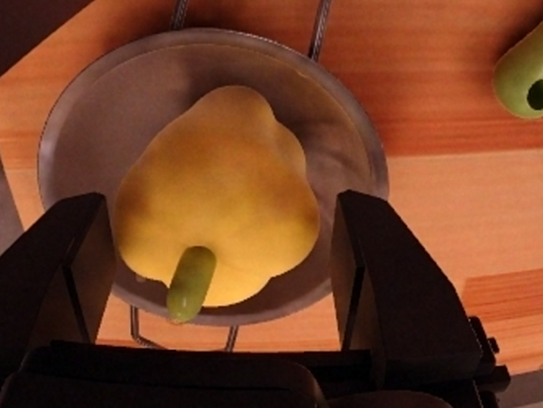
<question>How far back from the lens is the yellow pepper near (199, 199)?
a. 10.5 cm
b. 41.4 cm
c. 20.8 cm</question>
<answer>a</answer>
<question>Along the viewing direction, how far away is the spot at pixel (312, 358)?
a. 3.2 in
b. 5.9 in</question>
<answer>a</answer>
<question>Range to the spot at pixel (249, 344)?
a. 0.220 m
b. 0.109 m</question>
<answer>a</answer>
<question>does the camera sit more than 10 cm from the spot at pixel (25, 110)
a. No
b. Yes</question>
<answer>b</answer>
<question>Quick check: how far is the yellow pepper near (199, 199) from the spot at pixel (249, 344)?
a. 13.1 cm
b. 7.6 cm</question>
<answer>a</answer>
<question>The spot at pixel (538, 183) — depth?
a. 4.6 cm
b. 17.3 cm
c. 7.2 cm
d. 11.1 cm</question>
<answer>b</answer>
